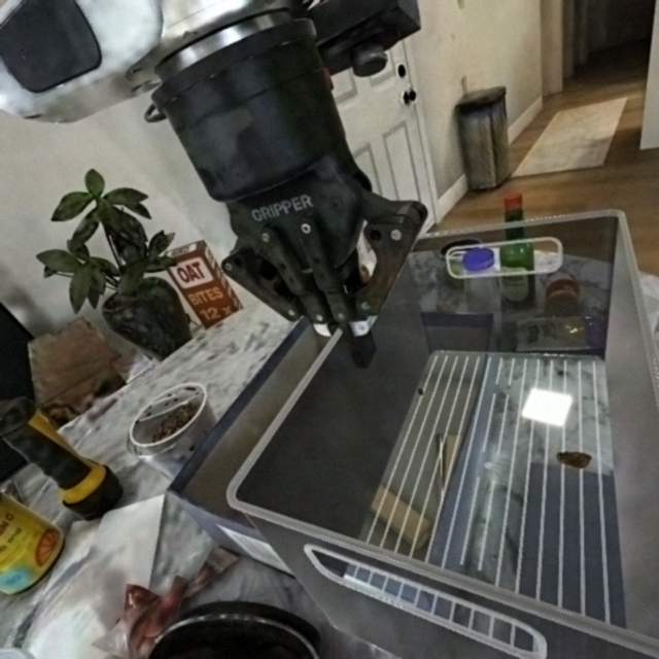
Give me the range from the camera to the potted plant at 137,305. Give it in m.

0.895 m.

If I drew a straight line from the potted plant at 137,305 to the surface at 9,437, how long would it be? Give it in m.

0.475 m.

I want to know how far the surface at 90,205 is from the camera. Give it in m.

1.147 m.

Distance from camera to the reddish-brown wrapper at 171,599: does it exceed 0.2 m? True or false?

True.

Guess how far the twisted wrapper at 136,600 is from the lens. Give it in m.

0.398 m.

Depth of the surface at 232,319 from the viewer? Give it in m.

0.926 m.

